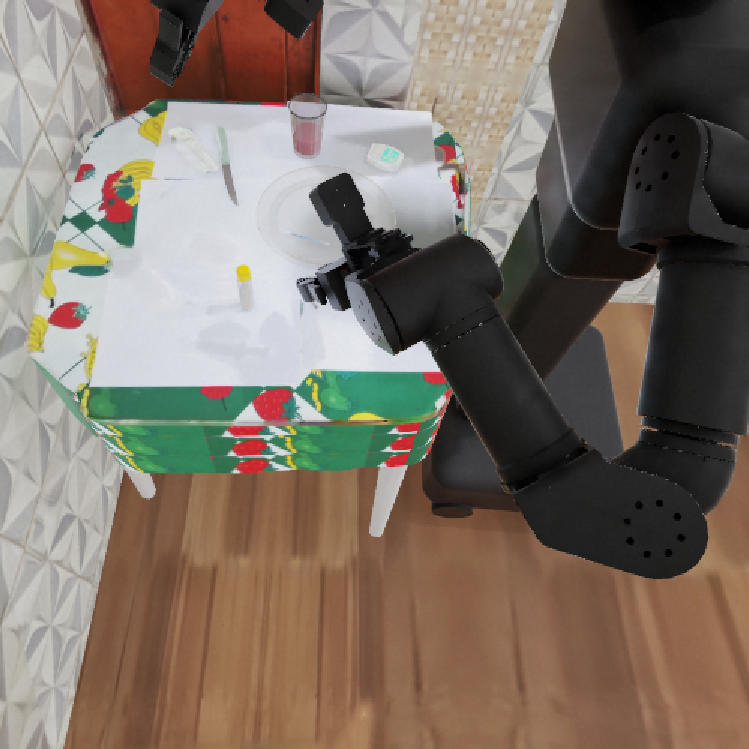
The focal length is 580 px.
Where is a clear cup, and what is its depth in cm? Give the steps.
Location: (306, 114)
Opposite edges: (307, 93), (307, 158)
Apparent size = 158 - 93 = 65 px
True size: about 11.3 cm
Depth = focal length * true size / apparent size = 580 * 11.3 / 65 = 100.8 cm
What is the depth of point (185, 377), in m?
0.83
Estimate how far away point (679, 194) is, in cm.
47.5
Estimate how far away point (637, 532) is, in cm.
44.0
